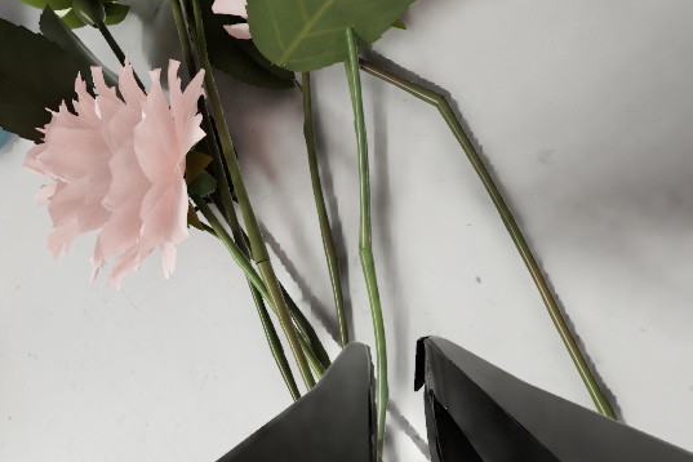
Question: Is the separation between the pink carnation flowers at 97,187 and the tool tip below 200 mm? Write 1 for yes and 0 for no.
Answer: 1

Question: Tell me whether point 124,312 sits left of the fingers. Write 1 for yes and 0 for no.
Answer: 1

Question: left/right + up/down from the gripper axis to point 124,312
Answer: Left: 13.2 cm / down: 4.6 cm.

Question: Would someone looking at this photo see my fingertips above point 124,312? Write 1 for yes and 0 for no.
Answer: 0.

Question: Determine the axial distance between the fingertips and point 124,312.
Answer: About 11.1 cm.

